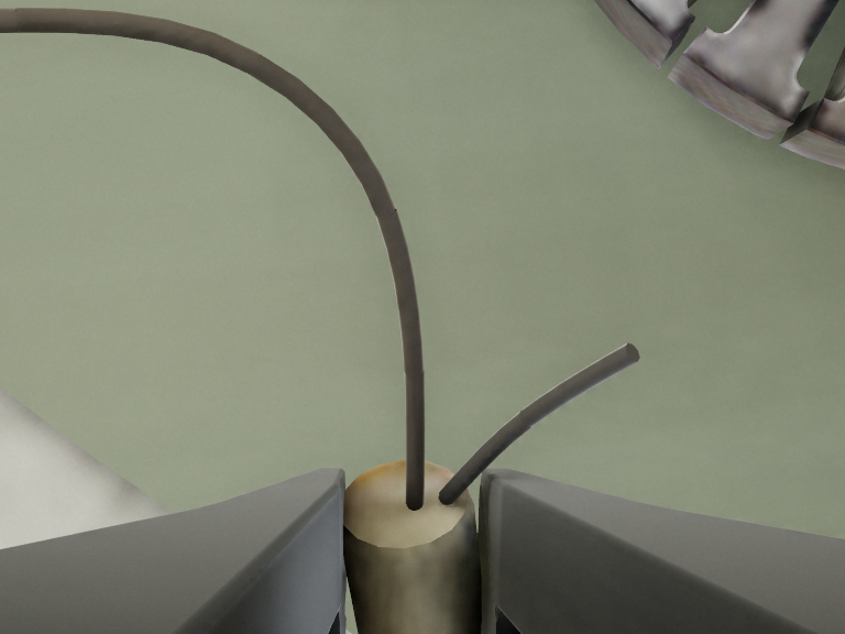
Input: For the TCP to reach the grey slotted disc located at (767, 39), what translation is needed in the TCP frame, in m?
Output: To get to the grey slotted disc located at (767, 39): 0.034 metres to the right, 0.042 metres up and 0.018 metres forward.
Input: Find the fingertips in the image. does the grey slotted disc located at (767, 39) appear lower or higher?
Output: In the image, the grey slotted disc located at (767, 39) appears higher than the fingertips.
